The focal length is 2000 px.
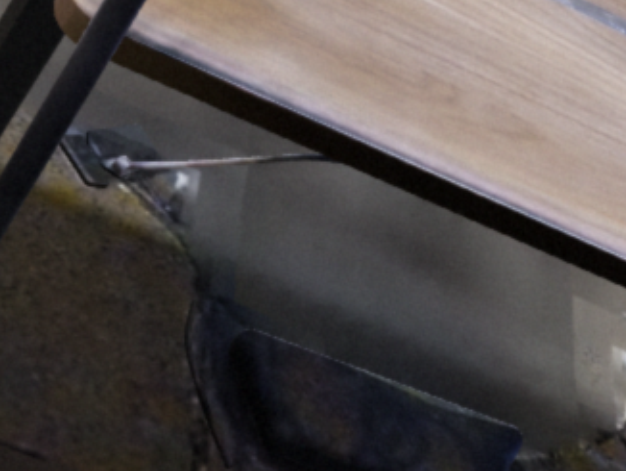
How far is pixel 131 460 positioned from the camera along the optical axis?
7.276 ft

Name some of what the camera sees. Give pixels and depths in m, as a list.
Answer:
- dark container (317, 418): 2.323 m

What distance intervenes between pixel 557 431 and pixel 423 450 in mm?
290

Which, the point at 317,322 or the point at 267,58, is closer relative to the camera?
the point at 267,58

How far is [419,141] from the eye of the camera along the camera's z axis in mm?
1365

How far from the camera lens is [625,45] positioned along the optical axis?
5.157ft

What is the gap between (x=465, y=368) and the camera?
2581 millimetres

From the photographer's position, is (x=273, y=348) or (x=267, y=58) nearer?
(x=267, y=58)

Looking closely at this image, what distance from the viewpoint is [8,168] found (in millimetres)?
1316

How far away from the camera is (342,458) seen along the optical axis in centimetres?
231.6

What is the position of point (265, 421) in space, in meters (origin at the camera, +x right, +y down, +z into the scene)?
(-0.054, 0.214, 2.302)

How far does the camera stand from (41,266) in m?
2.325

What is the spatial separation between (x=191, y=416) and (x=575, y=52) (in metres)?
0.911

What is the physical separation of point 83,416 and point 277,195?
1.638 ft

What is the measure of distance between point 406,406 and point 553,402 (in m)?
0.302

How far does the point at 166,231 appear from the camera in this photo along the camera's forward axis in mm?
2460

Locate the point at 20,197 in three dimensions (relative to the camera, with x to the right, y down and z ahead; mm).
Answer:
(-191, -25, 1327)
